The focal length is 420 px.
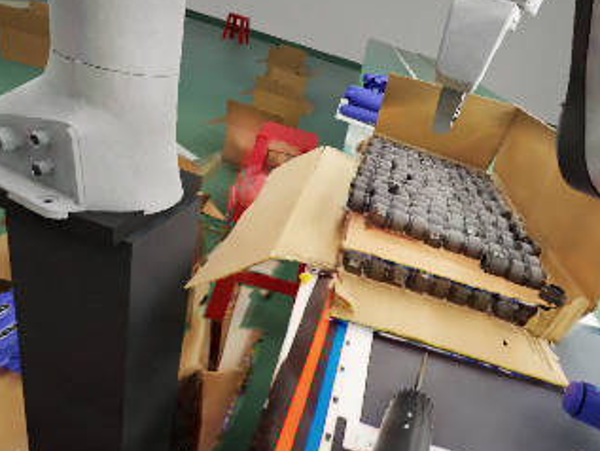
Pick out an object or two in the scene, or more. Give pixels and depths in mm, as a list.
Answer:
- cardboard (477, 277): 449 mm

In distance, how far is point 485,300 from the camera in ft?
1.430

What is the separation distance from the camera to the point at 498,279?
1.499 ft

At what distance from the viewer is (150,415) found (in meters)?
0.666

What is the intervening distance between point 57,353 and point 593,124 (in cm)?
60.3

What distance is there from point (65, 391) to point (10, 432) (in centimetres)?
21.3

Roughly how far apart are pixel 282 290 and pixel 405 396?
1.079 metres

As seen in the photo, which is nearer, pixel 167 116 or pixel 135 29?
pixel 135 29

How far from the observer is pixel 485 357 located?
38.1 cm

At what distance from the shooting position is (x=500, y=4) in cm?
31.0

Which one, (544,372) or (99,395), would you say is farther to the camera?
(99,395)

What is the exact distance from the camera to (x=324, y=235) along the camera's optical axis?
1.727 ft

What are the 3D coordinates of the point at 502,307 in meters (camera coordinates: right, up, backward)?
(0.223, -0.091, -0.432)

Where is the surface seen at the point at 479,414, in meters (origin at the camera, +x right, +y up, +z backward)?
(0.151, -0.158, -0.332)

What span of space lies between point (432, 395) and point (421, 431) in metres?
0.085

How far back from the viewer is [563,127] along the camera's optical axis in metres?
0.238

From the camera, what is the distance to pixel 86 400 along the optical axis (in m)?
0.579

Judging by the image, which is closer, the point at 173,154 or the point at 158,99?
the point at 158,99
